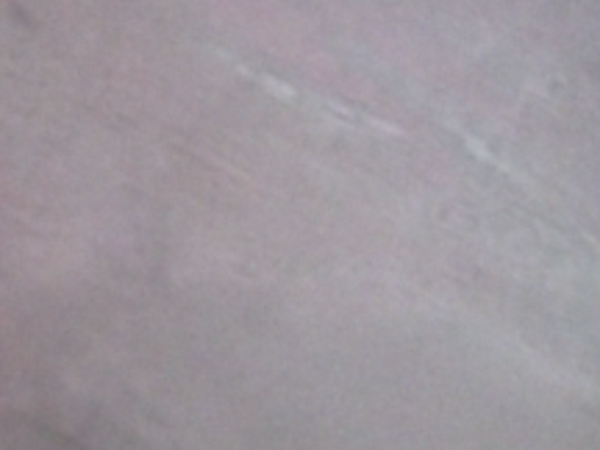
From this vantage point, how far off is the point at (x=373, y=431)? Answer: The depth is 0.270 metres.
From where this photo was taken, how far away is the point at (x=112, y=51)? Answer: Close to 0.307 metres.
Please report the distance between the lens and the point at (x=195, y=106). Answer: The point at (x=195, y=106) sits about 0.306 metres away.
